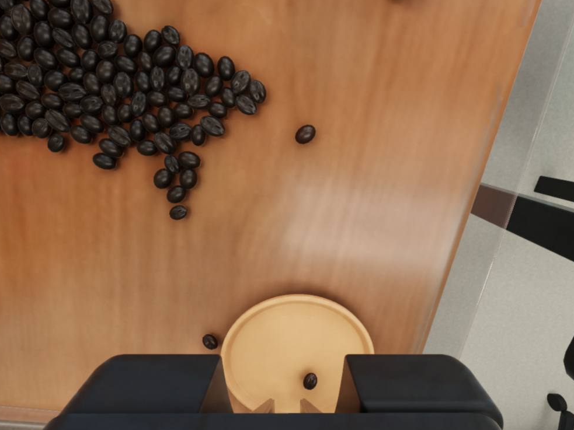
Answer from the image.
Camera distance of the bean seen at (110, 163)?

12.8 cm

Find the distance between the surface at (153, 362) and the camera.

4.7 cm

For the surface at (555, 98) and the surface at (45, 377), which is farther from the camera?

the surface at (555, 98)

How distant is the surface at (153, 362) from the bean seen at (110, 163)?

10.8 cm

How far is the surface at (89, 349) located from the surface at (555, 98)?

112.8 cm

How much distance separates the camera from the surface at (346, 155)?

13.0 cm

